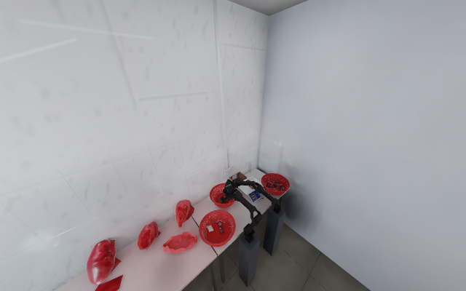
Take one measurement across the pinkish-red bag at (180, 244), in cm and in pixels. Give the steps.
True size ~ 15.0 cm
Edges: (177, 235), (182, 251)
Apparent size = sqrt((182 - 177)**2 + (251 - 235)**2) = 17 px
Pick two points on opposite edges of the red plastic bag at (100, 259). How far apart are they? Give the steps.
True size ~ 22.0 cm
Edges: (91, 251), (112, 270)
Apparent size = sqrt((112 - 91)**2 + (270 - 251)**2) = 28 px
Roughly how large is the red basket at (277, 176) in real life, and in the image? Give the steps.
True size ~ 35.8 cm
Edges: (262, 184), (289, 184)
Apparent size = 289 - 262 = 27 px
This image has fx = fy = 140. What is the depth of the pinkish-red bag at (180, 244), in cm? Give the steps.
Depth = focal length * true size / apparent size = 140 * 15.0 / 17 = 123.5 cm
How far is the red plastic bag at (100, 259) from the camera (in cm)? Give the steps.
Depth = focal length * true size / apparent size = 140 * 22.0 / 28 = 110.0 cm
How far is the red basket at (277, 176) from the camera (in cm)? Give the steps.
Depth = focal length * true size / apparent size = 140 * 35.8 / 27 = 185.6 cm
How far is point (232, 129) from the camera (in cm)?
169.8
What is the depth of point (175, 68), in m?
1.07
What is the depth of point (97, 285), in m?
1.04
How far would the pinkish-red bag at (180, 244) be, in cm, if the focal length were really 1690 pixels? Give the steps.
Depth = focal length * true size / apparent size = 1690 * 15.0 / 17 = 1491.2 cm
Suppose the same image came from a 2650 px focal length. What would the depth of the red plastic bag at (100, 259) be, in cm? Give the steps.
Depth = focal length * true size / apparent size = 2650 * 22.0 / 28 = 2082.1 cm
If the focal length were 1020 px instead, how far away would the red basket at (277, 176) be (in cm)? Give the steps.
Depth = focal length * true size / apparent size = 1020 * 35.8 / 27 = 1352.4 cm
